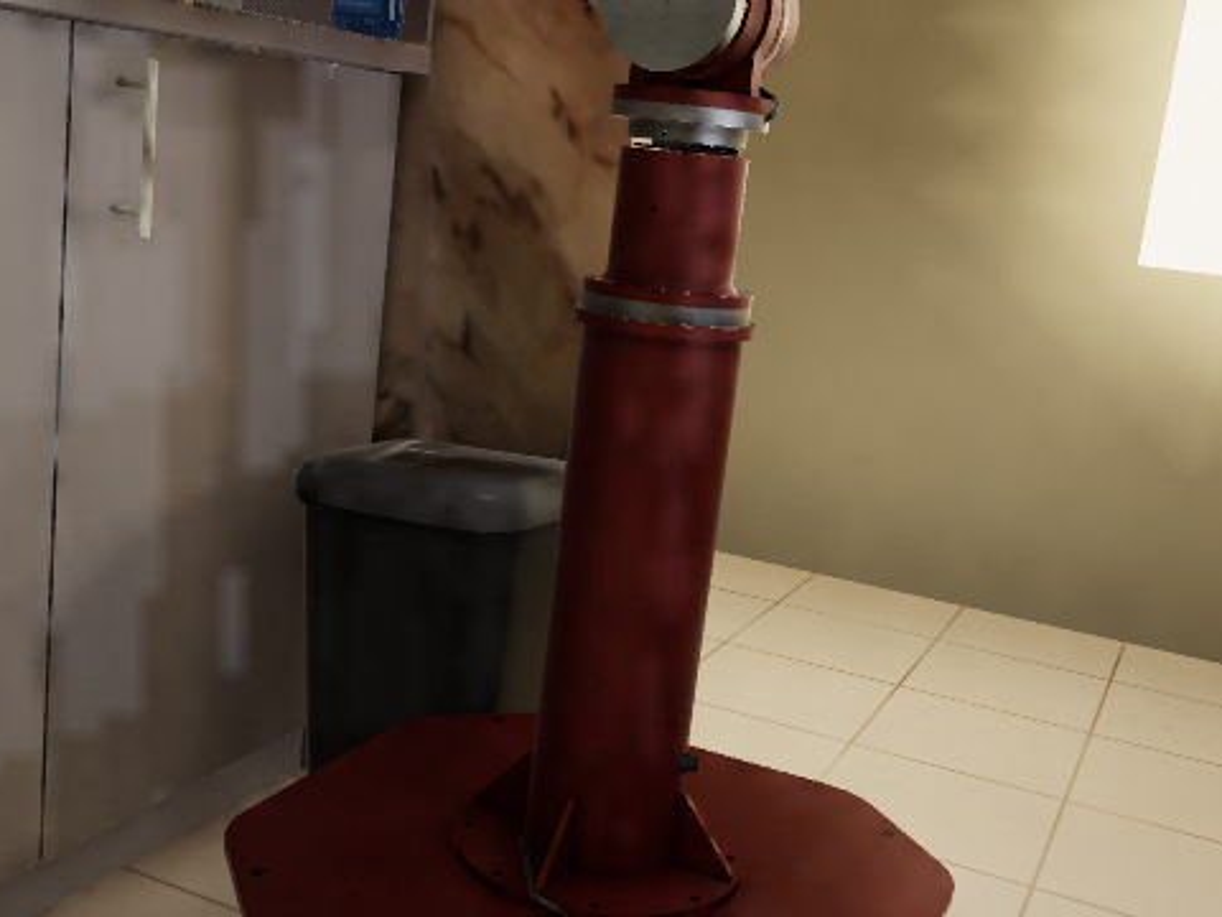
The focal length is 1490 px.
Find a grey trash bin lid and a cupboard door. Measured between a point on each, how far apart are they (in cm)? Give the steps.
Grey trash bin lid: pixel (497, 492), depth ≈ 151.4 cm
Cupboard door: pixel (260, 197), depth ≈ 156.0 cm
Difference across the image ≈ 39.7 cm
Depth difference = 156.0 − 151.4 = 4.6 cm
Total distance = √(difference across the image² + depth difference²) = √(39.7² + 4.6²) = 40.0 cm
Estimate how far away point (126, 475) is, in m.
1.450
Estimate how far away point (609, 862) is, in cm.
121.7
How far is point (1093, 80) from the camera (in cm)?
279.5
